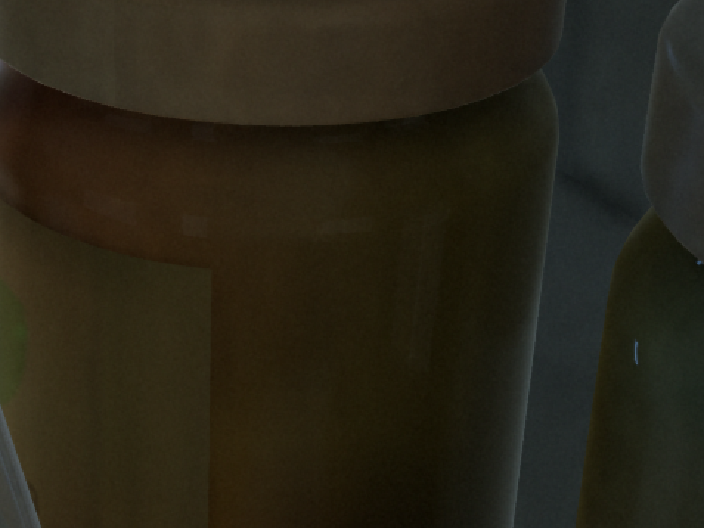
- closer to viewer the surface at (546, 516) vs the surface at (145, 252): The surface at (145, 252).
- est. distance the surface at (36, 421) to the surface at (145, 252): 3.0 cm.
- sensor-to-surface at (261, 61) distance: 14.4 cm.
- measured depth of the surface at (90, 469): 16.9 cm.
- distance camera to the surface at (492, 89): 15.6 cm.
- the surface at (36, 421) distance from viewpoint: 17.2 cm.
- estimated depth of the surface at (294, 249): 15.2 cm.
